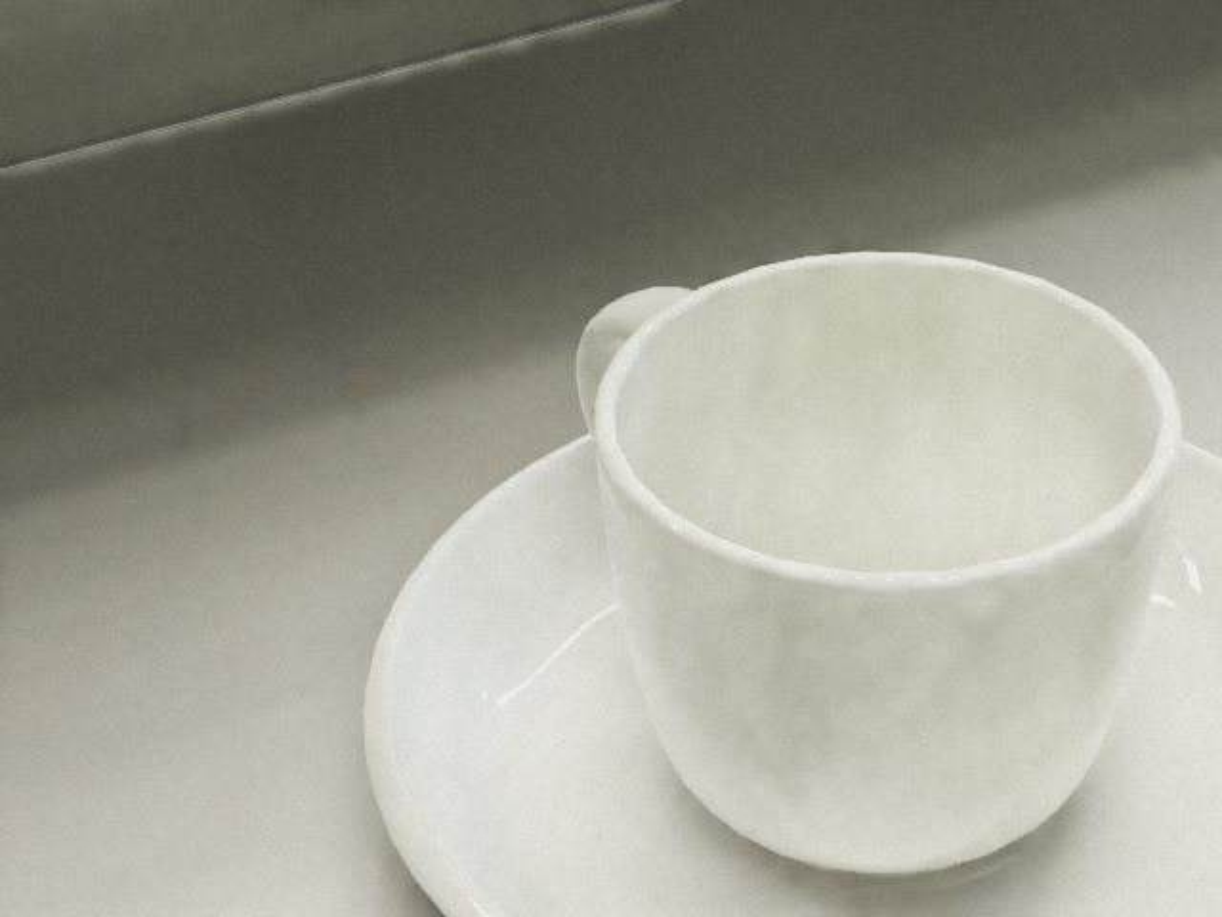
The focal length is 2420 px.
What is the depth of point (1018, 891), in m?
0.270
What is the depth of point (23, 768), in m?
0.303
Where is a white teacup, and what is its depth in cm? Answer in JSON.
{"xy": [904, 589], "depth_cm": 23.4}
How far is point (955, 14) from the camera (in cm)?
45.2
